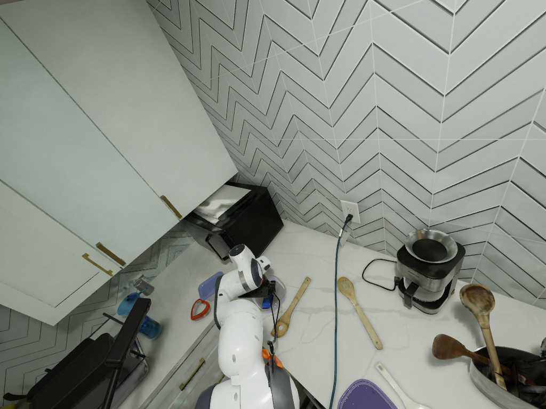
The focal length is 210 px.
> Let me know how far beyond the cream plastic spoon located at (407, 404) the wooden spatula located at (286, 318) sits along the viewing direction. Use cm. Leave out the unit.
31.2
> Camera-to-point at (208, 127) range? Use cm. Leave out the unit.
118.1
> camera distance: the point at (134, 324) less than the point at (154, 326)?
Yes
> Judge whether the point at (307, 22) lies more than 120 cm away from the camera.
No
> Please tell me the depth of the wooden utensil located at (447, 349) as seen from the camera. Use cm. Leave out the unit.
54.1
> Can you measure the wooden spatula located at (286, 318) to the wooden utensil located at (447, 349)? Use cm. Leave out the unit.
56.7
